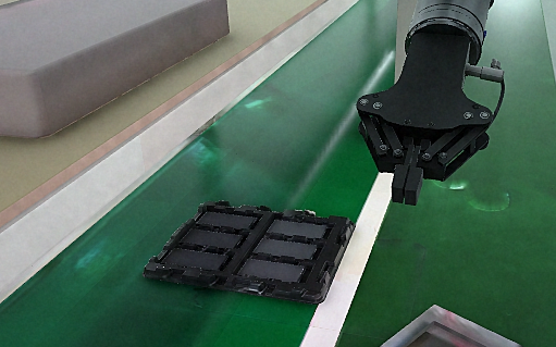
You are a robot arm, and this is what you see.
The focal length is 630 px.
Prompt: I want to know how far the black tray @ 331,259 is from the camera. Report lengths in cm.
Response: 88.6 cm.

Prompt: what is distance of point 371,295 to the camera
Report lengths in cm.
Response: 82.5 cm.

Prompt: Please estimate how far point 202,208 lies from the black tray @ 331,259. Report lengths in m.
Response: 0.262 m.

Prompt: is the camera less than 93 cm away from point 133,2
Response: Yep.

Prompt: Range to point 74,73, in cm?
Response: 27.9 cm.

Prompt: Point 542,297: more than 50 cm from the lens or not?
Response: Yep.

